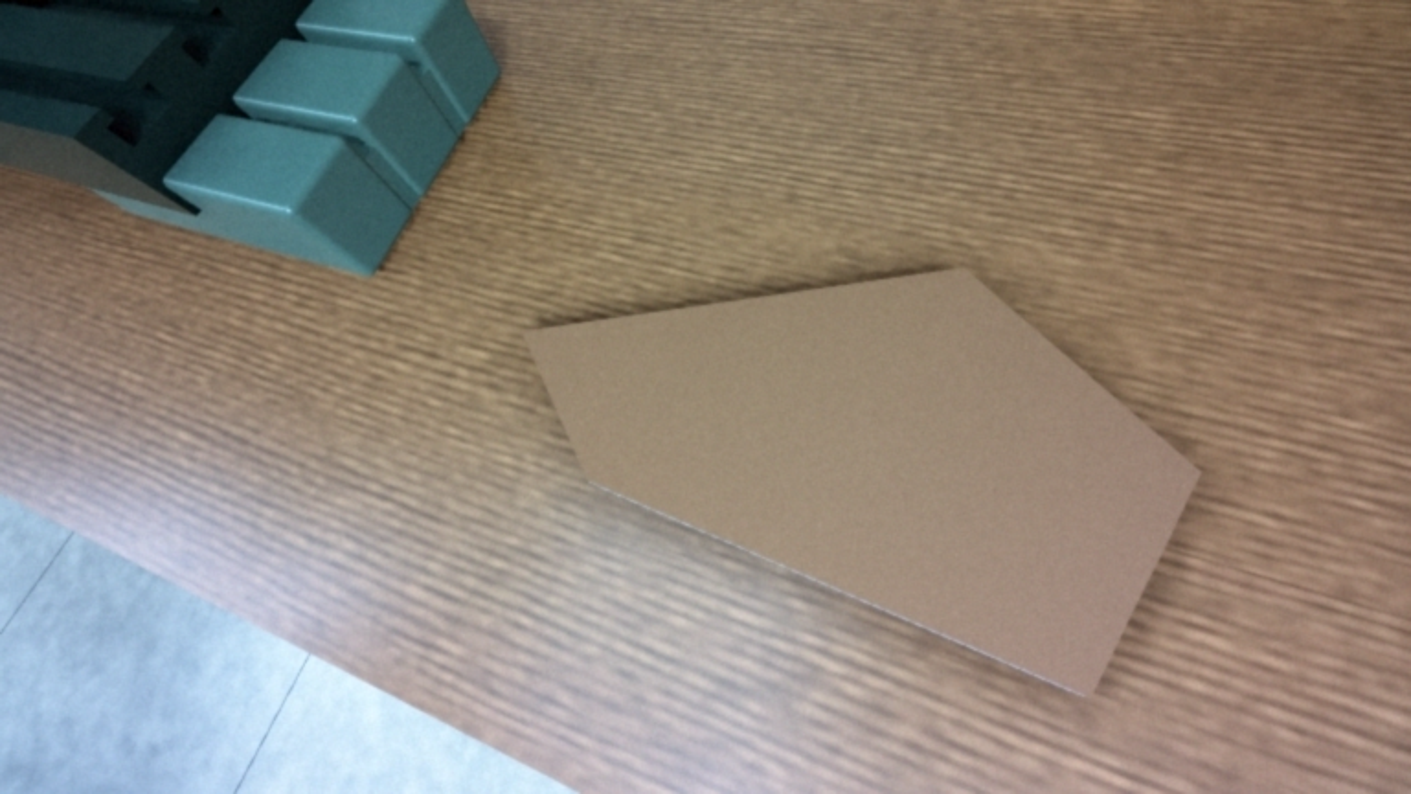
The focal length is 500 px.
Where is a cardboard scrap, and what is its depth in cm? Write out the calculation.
Position in the image: (882, 414)
Edge pixels: (789, 569), (917, 274)
Apparent size = √((917 - 789)² + (569 - 274)²) = 322 px
Physical size ≈ 5.2 cm
Distance from the camera = focal length · physical size / apparent size = 500 · 5.2 / 322 = 8.1 cm
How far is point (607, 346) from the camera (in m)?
0.087
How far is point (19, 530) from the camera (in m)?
0.969
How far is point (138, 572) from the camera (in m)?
0.904
